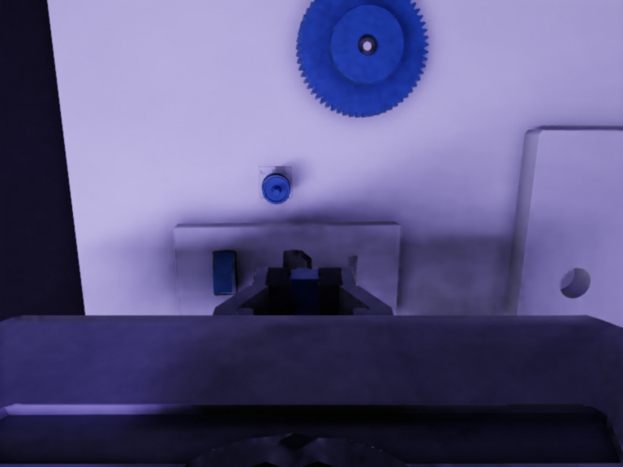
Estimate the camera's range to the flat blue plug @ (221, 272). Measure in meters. Around 0.211 meters.
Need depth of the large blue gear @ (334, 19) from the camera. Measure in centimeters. 20.2 centimeters from the camera.
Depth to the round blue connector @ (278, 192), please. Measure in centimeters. The round blue connector @ (278, 192) sits about 19.4 centimeters away.
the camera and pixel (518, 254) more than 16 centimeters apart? Yes.
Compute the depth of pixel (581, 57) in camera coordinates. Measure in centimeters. Roughly 22.5 centimeters from the viewpoint.
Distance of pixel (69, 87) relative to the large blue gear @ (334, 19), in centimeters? approx 12.8 centimeters
